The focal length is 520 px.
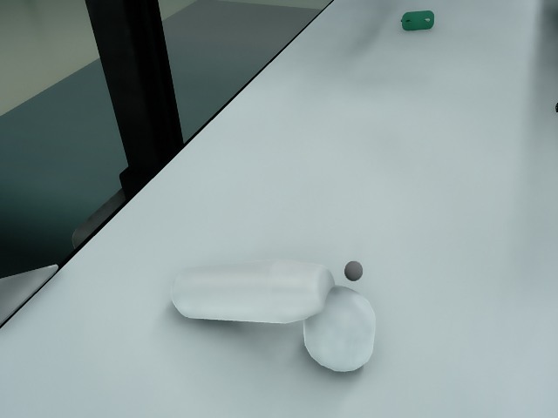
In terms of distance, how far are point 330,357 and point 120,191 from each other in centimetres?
119.5

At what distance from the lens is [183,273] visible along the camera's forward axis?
0.312 metres

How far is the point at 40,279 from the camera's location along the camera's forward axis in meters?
0.344

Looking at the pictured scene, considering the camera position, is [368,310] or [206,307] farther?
[206,307]

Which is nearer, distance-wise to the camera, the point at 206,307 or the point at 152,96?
the point at 206,307

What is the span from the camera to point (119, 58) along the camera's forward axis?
109.3 cm

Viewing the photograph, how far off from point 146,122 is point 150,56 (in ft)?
0.482

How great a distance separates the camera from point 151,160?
48.89 inches

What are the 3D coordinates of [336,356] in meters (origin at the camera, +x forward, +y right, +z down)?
(0.271, 0.030, 0.078)

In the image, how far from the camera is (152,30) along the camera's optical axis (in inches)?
43.55

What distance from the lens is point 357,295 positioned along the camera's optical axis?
0.268 m

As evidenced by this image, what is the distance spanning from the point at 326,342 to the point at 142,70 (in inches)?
37.91

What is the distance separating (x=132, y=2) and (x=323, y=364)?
3.053 ft

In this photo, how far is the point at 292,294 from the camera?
0.263 meters

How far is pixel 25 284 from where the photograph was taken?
334 millimetres

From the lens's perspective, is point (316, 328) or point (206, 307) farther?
point (206, 307)

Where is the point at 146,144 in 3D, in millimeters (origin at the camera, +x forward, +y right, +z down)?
(1216, -311, -151)

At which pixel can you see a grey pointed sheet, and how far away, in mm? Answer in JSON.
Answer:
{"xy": [10, 293], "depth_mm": 325}
